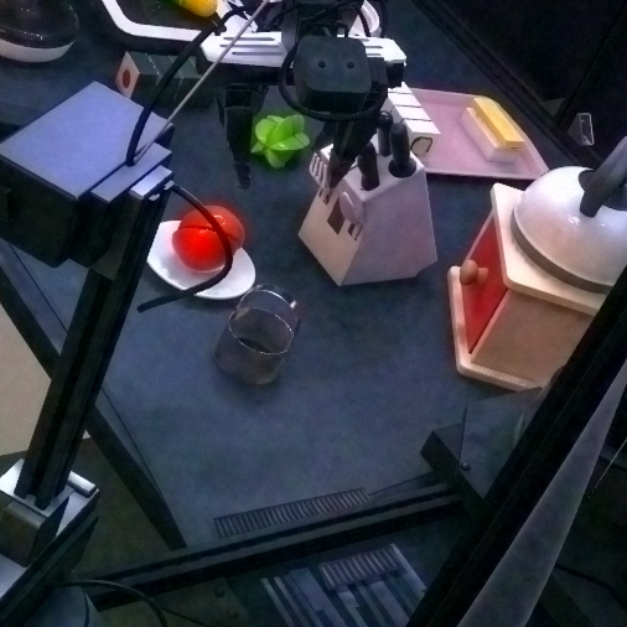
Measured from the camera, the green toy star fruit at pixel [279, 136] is 153 cm away.
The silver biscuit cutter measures 6 cm across.
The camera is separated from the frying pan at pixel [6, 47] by 149 cm.
